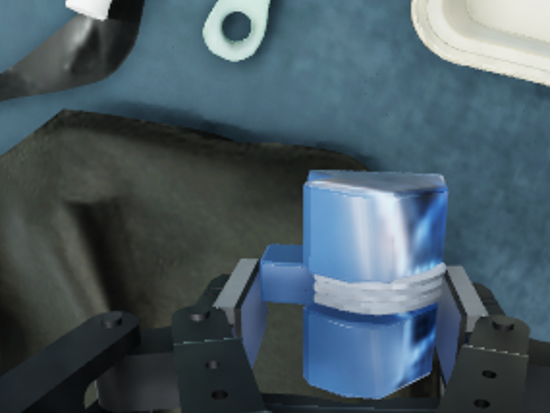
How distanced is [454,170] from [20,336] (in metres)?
0.257

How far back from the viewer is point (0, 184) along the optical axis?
263mm

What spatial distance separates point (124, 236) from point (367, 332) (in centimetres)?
16.4

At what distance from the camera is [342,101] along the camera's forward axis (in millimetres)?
270

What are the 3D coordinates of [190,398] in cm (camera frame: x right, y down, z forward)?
(-1.3, 2.8, 7.7)

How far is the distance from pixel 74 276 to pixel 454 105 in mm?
204

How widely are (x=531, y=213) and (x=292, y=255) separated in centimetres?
17.6

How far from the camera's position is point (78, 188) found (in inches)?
9.80

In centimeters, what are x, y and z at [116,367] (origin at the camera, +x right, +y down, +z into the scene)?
(-3.3, 3.3, 10.9)

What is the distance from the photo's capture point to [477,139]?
26.6 cm

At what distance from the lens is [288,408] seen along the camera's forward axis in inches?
3.33

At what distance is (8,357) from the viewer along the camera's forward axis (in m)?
0.292

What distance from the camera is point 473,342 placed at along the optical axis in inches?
4.00

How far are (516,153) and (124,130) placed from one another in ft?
0.634

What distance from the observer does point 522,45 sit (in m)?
0.226

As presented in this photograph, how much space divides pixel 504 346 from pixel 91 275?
0.673ft

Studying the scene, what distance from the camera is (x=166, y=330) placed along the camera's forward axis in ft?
0.395

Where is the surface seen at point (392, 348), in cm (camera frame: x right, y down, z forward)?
(3.0, 3.7, 13.9)
